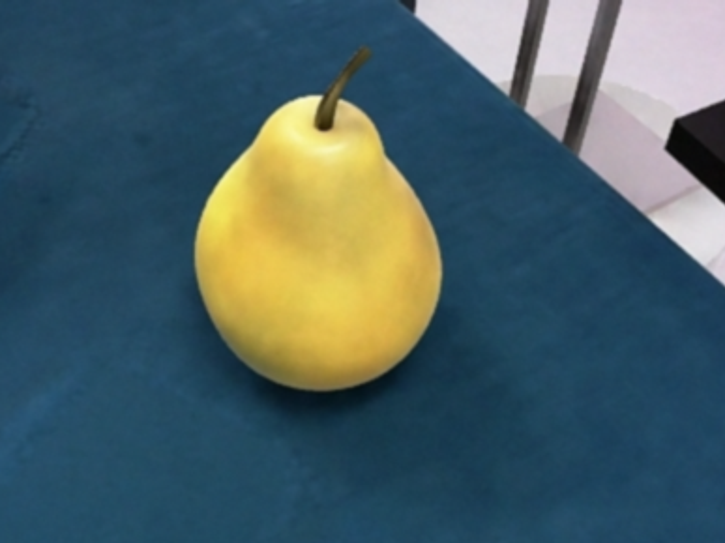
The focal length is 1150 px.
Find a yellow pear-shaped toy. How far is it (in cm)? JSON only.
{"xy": [308, 205], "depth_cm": 28.8}
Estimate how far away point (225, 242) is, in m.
0.309
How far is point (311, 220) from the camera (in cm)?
29.1
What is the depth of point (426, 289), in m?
0.322
